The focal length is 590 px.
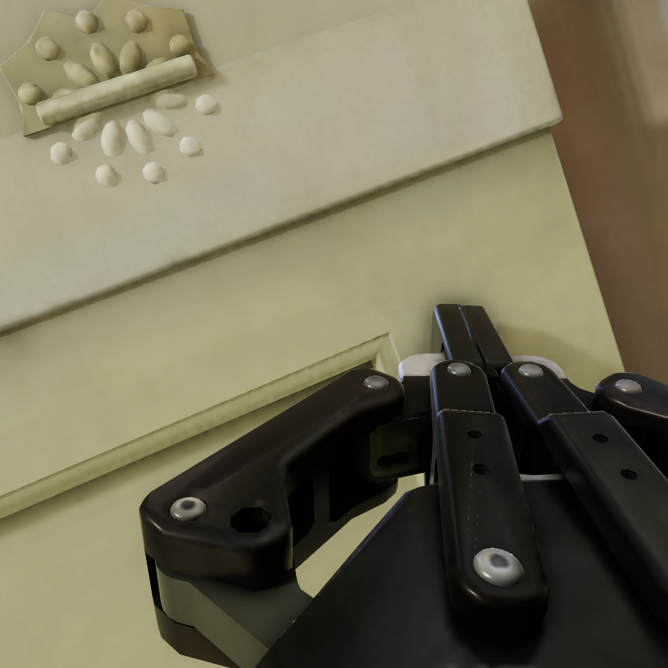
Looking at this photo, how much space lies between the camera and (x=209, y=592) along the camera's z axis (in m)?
0.09

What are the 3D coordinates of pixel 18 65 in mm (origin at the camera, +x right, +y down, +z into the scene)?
(-76, -65, 144)

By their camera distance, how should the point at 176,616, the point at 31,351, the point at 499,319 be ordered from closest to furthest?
1. the point at 176,616
2. the point at 31,351
3. the point at 499,319

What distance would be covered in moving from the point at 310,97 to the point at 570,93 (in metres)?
0.18

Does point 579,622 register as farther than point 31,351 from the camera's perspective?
No

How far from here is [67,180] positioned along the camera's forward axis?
149 millimetres

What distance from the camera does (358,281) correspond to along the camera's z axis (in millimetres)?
168

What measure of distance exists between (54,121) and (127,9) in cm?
3.3

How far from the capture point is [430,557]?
83 millimetres

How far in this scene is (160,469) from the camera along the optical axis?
6.62 inches

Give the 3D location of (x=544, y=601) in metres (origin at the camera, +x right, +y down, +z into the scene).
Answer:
(0.025, 0.032, 0.070)

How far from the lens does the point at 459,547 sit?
0.08 m

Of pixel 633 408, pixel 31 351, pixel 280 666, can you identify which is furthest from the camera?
pixel 31 351

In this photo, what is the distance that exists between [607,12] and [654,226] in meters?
0.09

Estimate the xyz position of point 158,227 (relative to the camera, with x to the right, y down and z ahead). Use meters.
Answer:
(-0.046, -0.028, 0.154)

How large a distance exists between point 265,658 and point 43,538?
0.12 metres

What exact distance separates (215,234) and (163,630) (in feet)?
0.32

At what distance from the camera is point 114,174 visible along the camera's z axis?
5.92 inches

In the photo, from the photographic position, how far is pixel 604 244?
0.981 ft

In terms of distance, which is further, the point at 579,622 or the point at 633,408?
the point at 633,408

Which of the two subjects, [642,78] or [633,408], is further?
[642,78]

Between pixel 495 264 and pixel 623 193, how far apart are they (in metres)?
0.14

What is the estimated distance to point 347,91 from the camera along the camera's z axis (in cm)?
16.1
